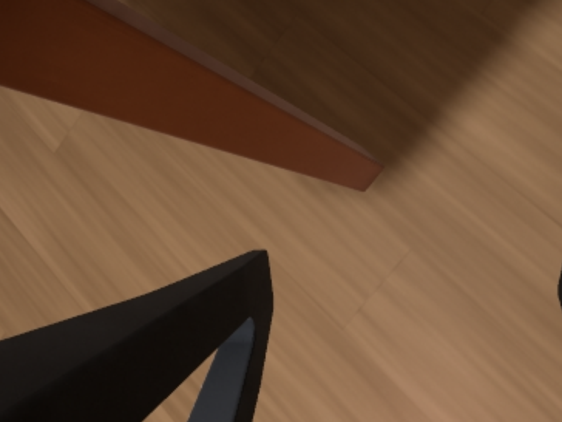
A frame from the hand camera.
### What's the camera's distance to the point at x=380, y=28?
Seen from the camera, the point at x=380, y=28 lies at a depth of 814 mm.

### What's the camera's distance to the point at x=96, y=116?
Seen from the camera, the point at x=96, y=116 lies at a depth of 1112 mm.

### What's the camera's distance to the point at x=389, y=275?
Seen from the camera, the point at x=389, y=275 lies at a depth of 783 mm.

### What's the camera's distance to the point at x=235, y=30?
Seen from the camera, the point at x=235, y=30 lies at a depth of 958 mm.

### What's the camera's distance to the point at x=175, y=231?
Seen from the camera, the point at x=175, y=231 lies at a depth of 1000 mm.

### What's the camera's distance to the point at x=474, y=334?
Seen from the camera, the point at x=474, y=334 lies at a depth of 710 mm.

